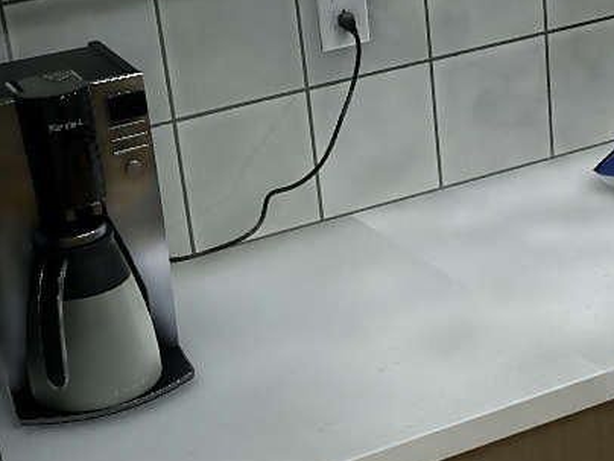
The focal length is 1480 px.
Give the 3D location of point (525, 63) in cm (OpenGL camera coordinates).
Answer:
(33.1, 25.3, -223.4)

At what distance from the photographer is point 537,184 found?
221.1 centimetres

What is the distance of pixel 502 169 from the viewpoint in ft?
7.457

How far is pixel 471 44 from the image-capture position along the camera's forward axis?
2.184m

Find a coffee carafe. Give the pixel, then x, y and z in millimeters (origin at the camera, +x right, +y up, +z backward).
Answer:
[79, 270], at (-249, -43, -1630)

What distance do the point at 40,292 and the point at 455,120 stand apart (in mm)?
839

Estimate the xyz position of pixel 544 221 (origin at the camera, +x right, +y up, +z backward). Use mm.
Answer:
(335, 13, -2073)

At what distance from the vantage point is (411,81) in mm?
2157

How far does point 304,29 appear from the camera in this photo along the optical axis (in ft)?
6.756

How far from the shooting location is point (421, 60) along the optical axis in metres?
2.155

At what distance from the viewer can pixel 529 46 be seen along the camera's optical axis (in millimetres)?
2229

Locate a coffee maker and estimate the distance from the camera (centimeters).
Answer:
(34, 174), 163.1 centimeters

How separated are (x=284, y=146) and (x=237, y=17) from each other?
202 millimetres

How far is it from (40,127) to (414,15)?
28.27 inches

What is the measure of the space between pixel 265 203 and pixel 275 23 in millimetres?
248

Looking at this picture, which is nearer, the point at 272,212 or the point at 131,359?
the point at 131,359

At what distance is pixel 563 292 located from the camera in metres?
1.847

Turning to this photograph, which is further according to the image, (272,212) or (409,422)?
(272,212)
